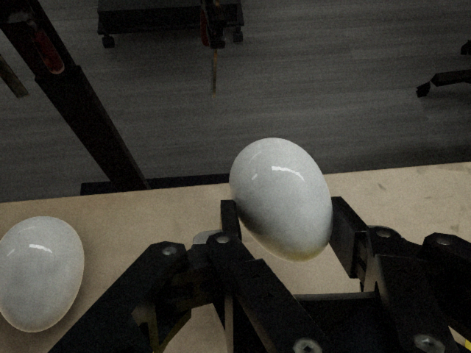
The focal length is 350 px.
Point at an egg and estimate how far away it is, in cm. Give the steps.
Location: (272, 207)
Edges: (258, 140), (306, 261)
Size in pixels = sqrt((306 - 258)^2 + (261 - 140)^2) = 130 px
True size ≈ 5.8 cm
Depth = focal length * true size / size in pixels = 350 * 5.8 / 130 = 15.6 cm
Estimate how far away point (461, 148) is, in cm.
135.4
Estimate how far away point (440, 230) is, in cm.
23.4
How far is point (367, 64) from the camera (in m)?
1.539
